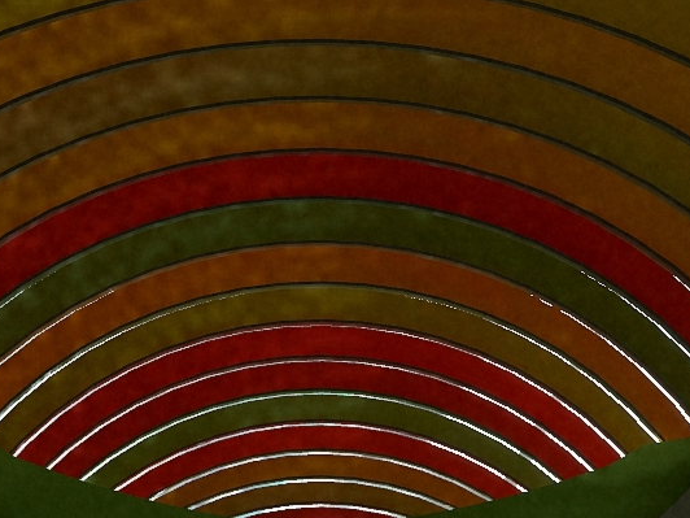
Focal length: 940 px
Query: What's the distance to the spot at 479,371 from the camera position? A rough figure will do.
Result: Roughly 5 inches from the viewpoint.
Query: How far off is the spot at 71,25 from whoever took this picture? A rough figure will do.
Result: Roughly 4 inches from the viewpoint.
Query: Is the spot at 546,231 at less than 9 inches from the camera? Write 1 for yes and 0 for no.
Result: 1
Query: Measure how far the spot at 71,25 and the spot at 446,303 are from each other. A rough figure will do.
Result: It comes to 2 inches.
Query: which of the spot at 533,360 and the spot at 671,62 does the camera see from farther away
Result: It's the spot at 533,360.
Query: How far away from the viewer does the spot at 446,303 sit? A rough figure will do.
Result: Roughly 5 inches from the viewpoint.
